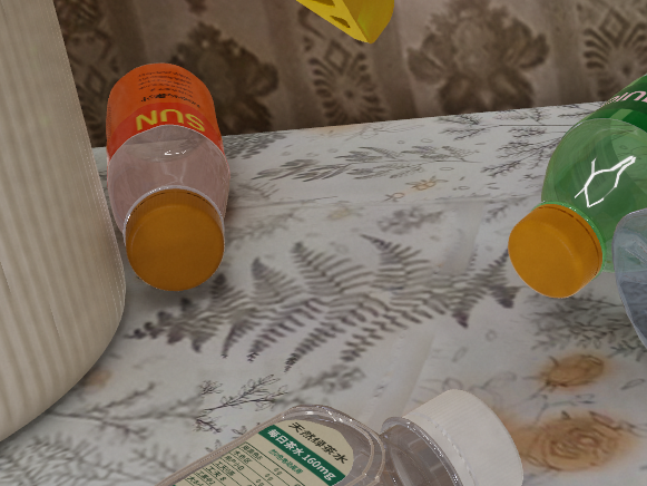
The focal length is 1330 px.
distance from camera to the plastic bottle at pixel (163, 106) ... 23.8 inches
far object the point at (201, 470) vs the point at (86, 19) ... the point at (86, 19)
the plastic bottle at pixel (163, 106) ↔ the point at (6, 401) distance ... 7.1 inches
straight-line distance the point at (165, 27) to the point at (215, 15) ... 1.2 inches
distance camera to the point at (335, 5) ... 14.5 inches
the point at (165, 27) camera depth ... 28.0 inches
estimated depth of the point at (215, 15) ... 27.5 inches
